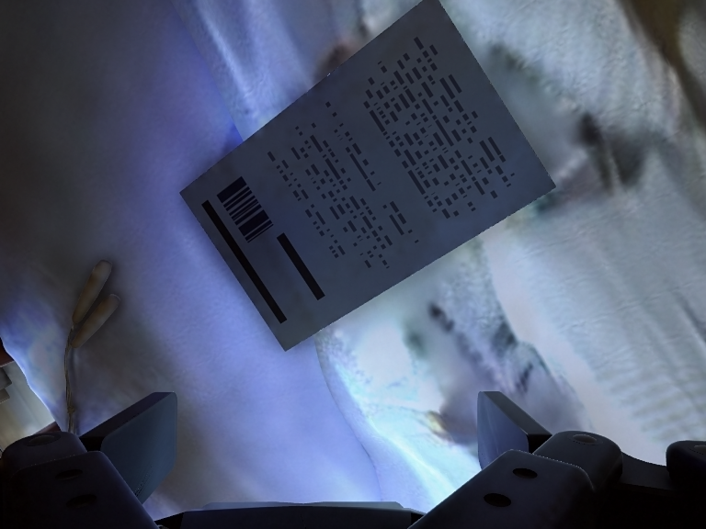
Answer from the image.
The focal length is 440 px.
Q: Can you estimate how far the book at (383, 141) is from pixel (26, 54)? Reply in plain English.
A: Best guess: 25.7 centimetres.
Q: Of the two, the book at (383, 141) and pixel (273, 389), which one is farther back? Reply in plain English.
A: Pixel (273, 389) is more distant.
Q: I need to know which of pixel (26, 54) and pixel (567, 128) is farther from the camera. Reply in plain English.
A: Pixel (26, 54) is further.
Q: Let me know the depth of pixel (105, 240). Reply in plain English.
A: It's roughly 31.5 centimetres from the lens.
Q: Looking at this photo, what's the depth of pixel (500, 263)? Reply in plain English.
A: Somewhere near 27.3 centimetres.
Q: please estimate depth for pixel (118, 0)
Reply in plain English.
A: Maybe 29.3 centimetres.
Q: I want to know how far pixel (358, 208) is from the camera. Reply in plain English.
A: About 26.6 centimetres.
